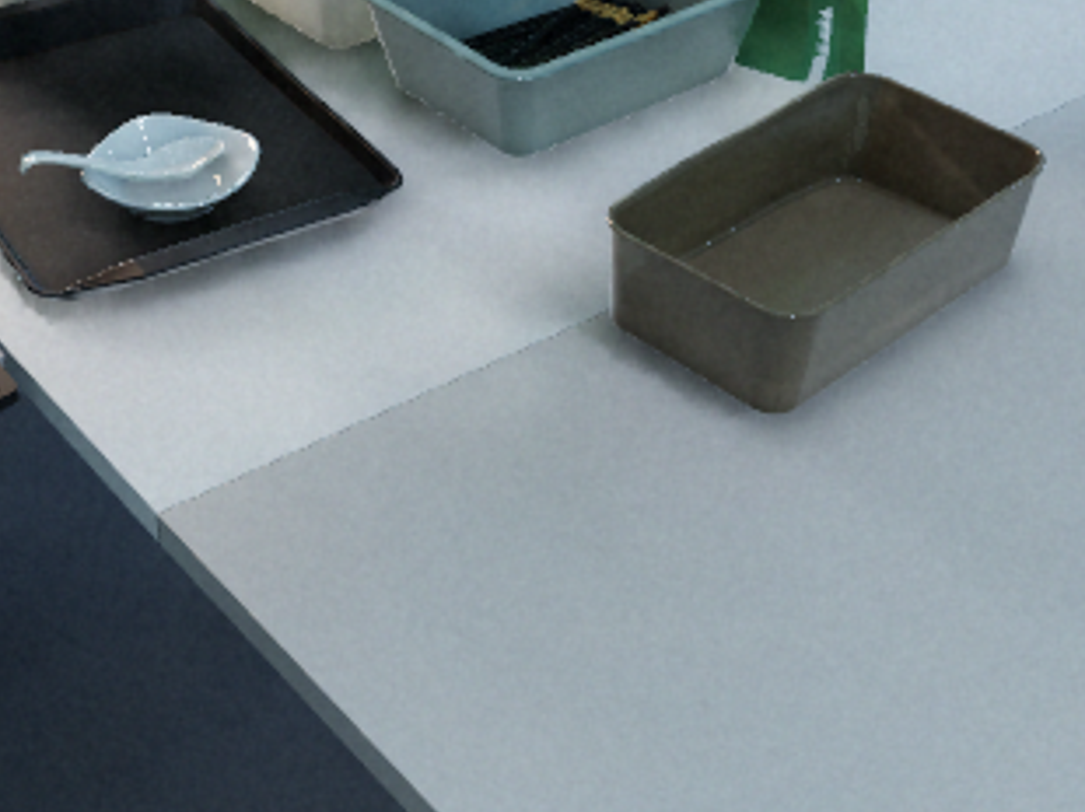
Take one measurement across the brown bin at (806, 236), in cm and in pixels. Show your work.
True span ~ 19.2 cm
Edges: (750, 122), (895, 339)
Span in pixels = sqrt((895 - 750)**2 + (339 - 122)**2) = 261 px
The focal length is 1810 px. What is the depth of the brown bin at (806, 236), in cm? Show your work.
Depth = focal length * true span / span in pixels = 1810 * 19.2 / 261 = 133.1 cm
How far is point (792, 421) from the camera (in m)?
1.171
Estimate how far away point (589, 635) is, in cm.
102.9
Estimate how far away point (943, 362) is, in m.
1.215
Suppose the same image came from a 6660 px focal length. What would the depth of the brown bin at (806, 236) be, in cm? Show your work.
Depth = focal length * true span / span in pixels = 6660 * 19.2 / 261 = 489.9 cm
